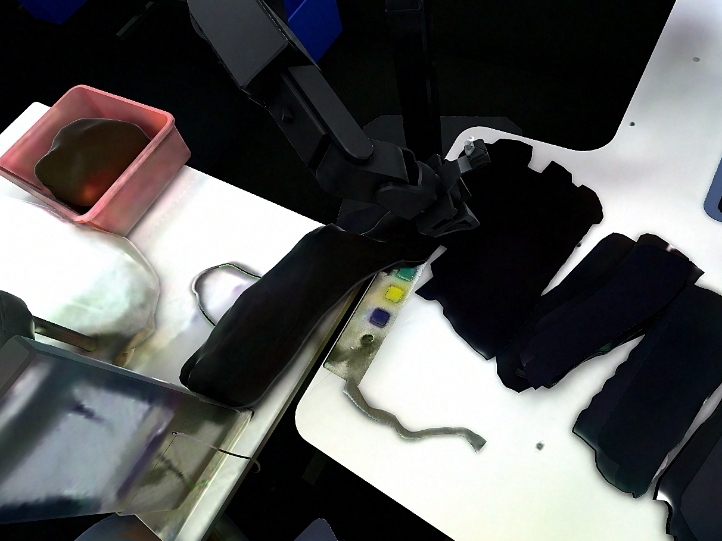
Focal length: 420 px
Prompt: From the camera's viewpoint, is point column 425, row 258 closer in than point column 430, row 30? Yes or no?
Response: Yes.

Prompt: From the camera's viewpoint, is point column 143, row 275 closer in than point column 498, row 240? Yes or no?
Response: No.

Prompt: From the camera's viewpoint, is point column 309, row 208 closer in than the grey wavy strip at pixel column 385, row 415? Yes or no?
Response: No.

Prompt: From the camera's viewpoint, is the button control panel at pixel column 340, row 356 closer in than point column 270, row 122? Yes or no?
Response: Yes.

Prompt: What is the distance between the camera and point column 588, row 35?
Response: From the viewpoint of this photo, point column 588, row 35 is 78.5 in away.

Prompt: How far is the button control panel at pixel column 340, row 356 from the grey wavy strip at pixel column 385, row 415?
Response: Taking depth into account, the button control panel at pixel column 340, row 356 and the grey wavy strip at pixel column 385, row 415 are 4.8 in apart.

